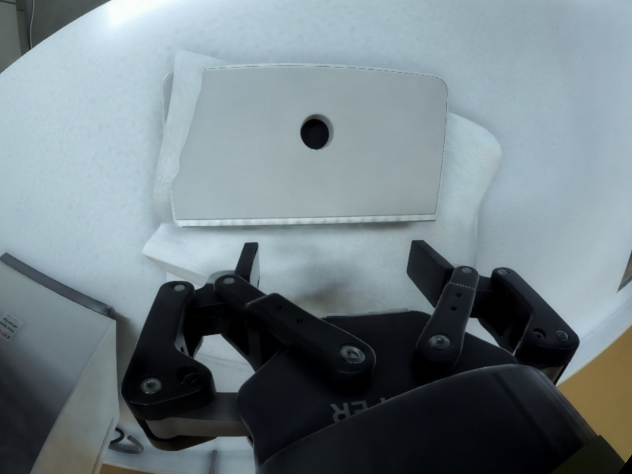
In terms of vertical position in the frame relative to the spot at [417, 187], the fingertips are further down.
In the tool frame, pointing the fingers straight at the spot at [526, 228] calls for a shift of 221 mm right and 16 mm down.
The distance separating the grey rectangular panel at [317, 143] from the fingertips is 65 mm.
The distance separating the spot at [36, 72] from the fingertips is 274 mm.
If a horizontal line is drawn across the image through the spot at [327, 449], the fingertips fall above it.
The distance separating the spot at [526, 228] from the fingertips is 230 mm.
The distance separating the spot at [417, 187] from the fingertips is 70 mm.
